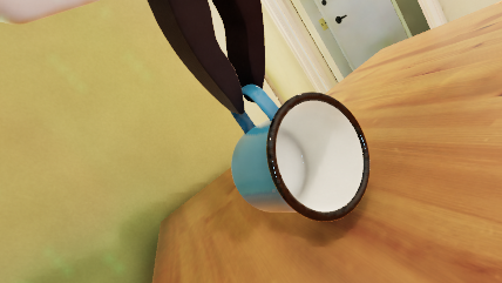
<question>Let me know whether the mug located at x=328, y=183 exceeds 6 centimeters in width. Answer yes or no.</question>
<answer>Yes</answer>
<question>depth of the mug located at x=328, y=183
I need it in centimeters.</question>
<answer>About 23.4 centimeters</answer>
